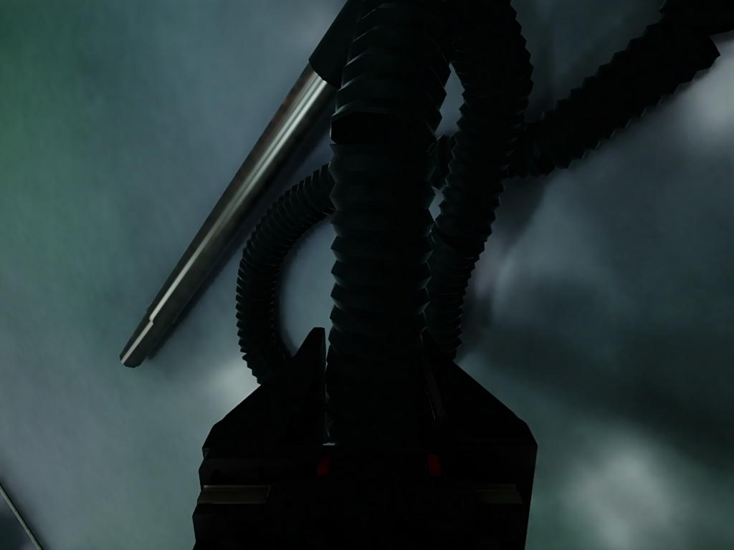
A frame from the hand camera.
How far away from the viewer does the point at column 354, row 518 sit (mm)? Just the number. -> 116
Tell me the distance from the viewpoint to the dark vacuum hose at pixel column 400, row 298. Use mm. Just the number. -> 162
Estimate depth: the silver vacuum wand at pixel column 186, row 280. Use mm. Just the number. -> 486
